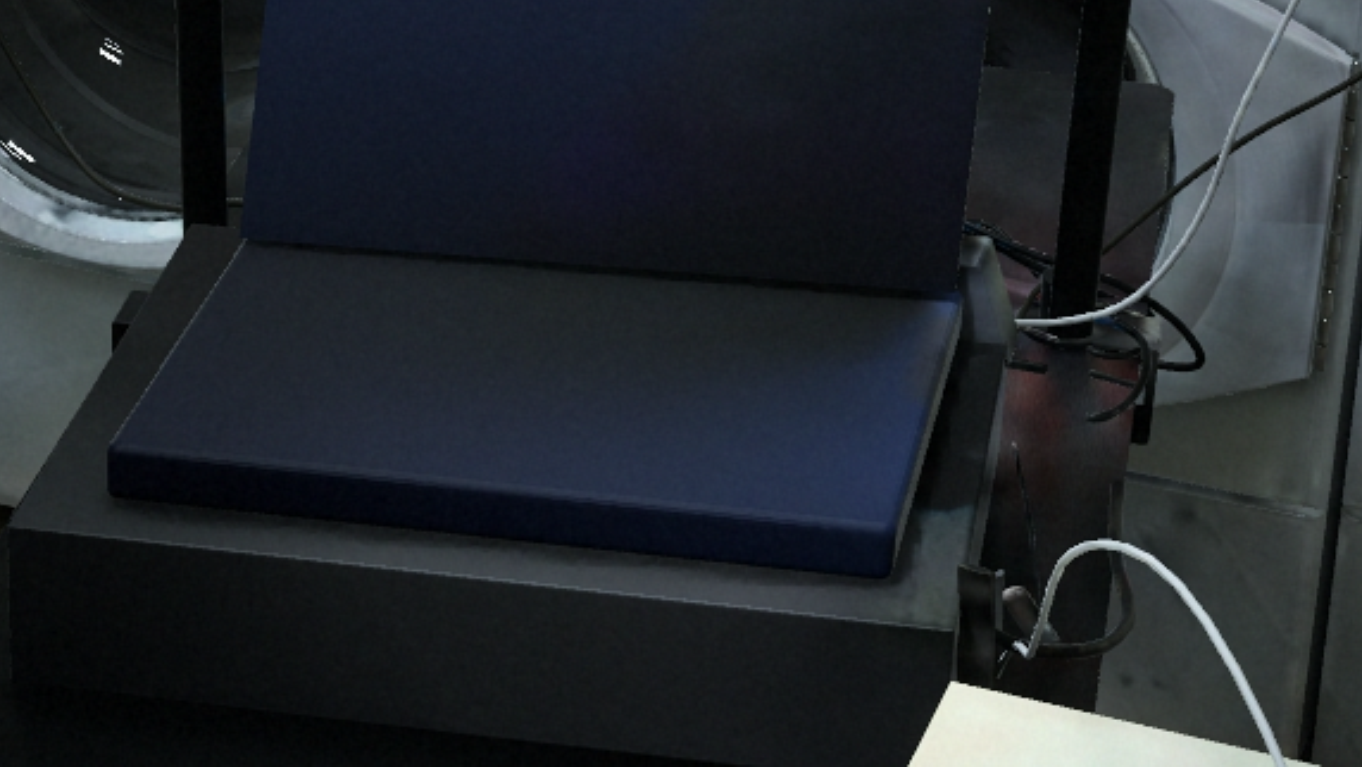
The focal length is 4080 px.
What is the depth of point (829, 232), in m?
2.239
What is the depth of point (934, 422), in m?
2.182
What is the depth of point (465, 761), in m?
2.040
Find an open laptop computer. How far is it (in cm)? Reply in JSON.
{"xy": [598, 317], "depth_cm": 220.2}
